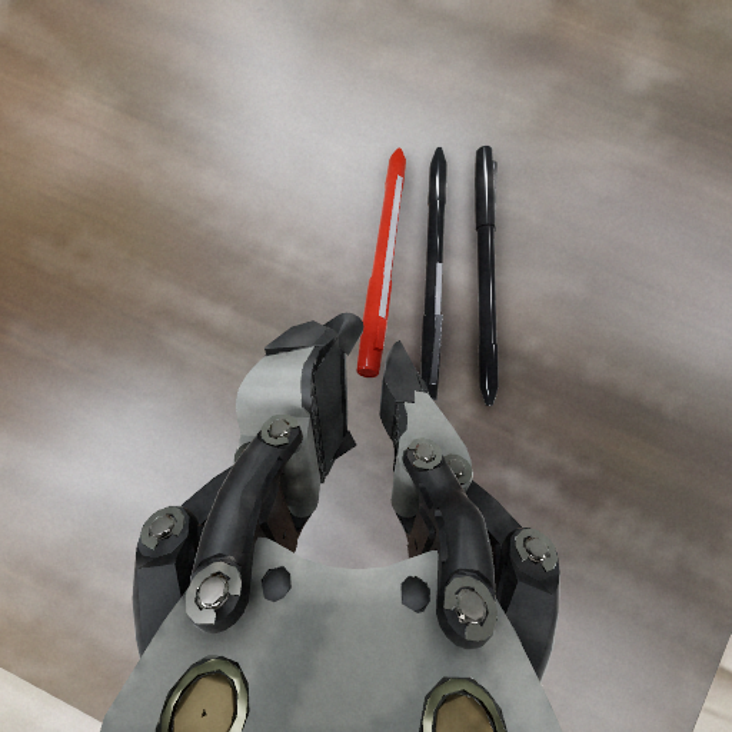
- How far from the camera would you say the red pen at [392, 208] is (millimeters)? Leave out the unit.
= 167
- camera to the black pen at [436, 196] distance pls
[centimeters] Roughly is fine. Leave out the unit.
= 18
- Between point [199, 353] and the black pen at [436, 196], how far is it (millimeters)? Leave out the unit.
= 163
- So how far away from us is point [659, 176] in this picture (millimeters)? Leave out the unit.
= 192
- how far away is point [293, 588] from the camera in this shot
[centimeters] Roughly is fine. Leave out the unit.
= 6
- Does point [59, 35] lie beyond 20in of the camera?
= No.
